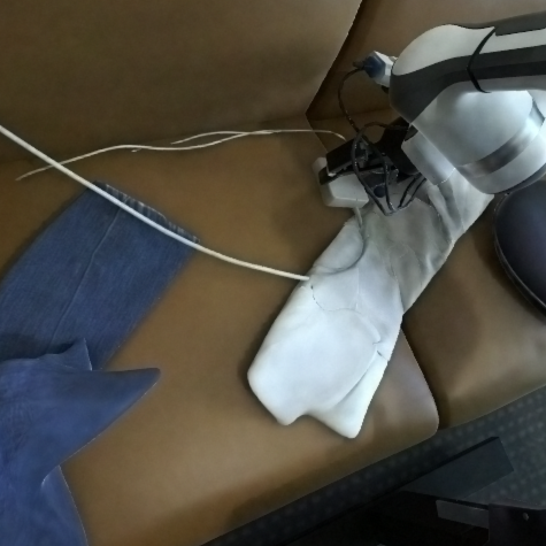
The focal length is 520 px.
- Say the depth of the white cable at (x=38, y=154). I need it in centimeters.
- The white cable at (x=38, y=154) sits about 55.7 centimetres away.
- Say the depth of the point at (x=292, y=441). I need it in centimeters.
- The point at (x=292, y=441) sits about 63.3 centimetres away.
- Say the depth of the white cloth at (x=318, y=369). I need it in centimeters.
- The white cloth at (x=318, y=369) sits about 63.7 centimetres away.
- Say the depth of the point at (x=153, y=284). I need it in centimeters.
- The point at (x=153, y=284) sits about 63.6 centimetres away.
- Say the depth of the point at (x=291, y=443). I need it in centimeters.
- The point at (x=291, y=443) sits about 63.2 centimetres away.
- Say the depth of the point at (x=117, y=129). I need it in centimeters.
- The point at (x=117, y=129) sits about 65.9 centimetres away.
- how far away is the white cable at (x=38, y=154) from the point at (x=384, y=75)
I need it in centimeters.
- I'd say 40.4 centimetres.
